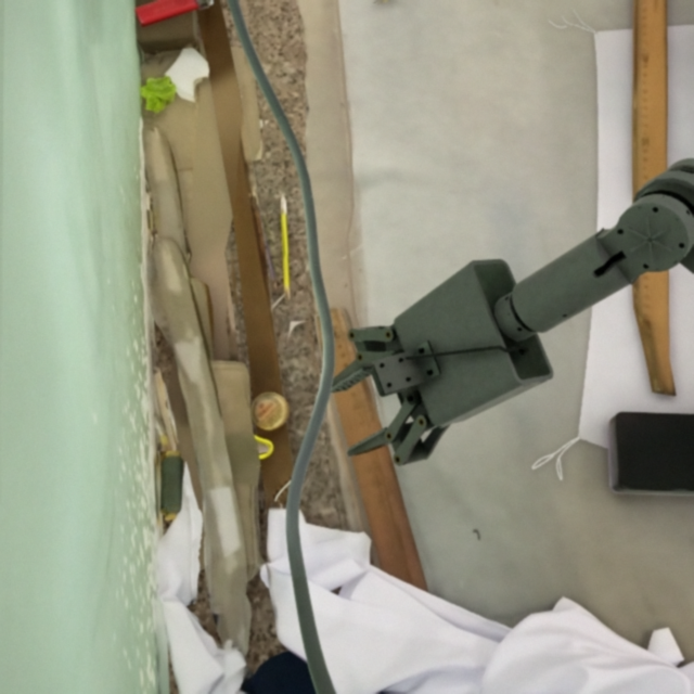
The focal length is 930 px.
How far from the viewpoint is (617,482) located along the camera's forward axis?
33.64 inches

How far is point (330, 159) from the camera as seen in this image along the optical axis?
38.75 inches

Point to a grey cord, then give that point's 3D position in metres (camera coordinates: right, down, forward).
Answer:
[295, 558], at (-0.027, 0.112, 0.491)

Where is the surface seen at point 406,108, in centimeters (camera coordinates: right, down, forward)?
(6.4, -25.6, 99.8)

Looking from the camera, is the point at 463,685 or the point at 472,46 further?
the point at 472,46

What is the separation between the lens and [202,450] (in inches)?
34.05

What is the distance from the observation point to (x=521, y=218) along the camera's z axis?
3.159 feet

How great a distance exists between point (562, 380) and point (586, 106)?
0.307 m

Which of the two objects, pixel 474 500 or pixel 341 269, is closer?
pixel 474 500

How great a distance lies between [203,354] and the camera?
894mm

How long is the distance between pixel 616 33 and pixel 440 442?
502 mm

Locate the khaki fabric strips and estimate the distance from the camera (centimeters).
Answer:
(214, 457), 86.3 centimeters

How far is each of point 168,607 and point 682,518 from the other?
1.580ft

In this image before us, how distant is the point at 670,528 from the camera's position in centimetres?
87.4

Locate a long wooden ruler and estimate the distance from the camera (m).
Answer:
[655, 103], 0.992 m

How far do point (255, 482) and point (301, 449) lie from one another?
13.04 inches

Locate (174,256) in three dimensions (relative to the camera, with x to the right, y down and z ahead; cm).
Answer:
(-17.5, -9.2, 94.0)

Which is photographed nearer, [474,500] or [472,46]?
[474,500]

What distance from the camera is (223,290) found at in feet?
3.087

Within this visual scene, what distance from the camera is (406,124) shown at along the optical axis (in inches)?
39.08

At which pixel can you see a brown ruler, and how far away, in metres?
(225, 68), 1.011 metres
